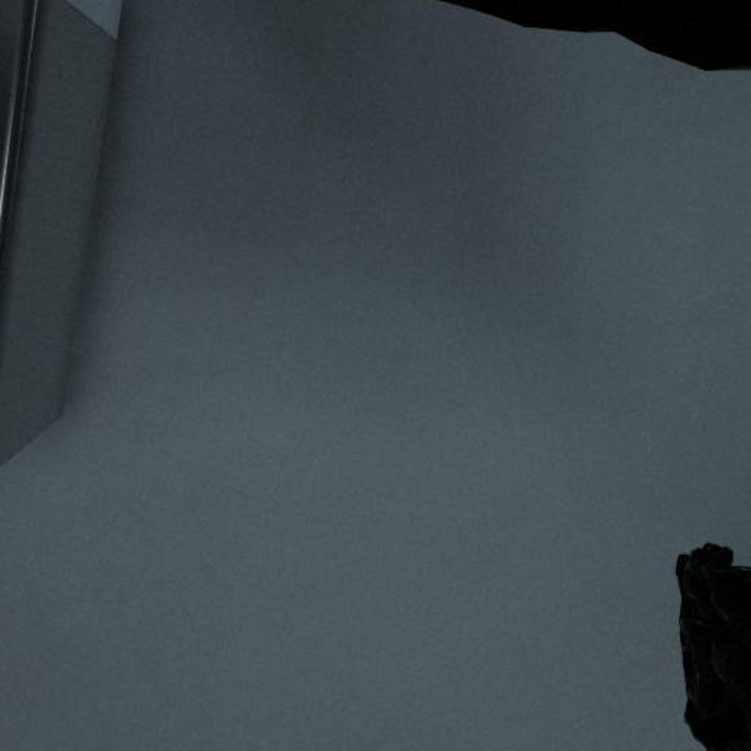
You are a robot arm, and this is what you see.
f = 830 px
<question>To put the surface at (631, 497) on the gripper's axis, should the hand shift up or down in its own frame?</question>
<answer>Down.</answer>
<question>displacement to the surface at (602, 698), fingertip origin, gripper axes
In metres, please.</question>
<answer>Right 0.092 metres, then down 0.090 metres, then forward 0.125 metres.</answer>
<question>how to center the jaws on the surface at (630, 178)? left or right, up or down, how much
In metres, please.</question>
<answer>Right 0.090 metres, then up 0.056 metres.</answer>
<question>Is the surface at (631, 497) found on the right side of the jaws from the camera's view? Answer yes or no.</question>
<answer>Yes.</answer>
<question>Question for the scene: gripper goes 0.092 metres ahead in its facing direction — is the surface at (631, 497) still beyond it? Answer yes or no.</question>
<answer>Yes.</answer>
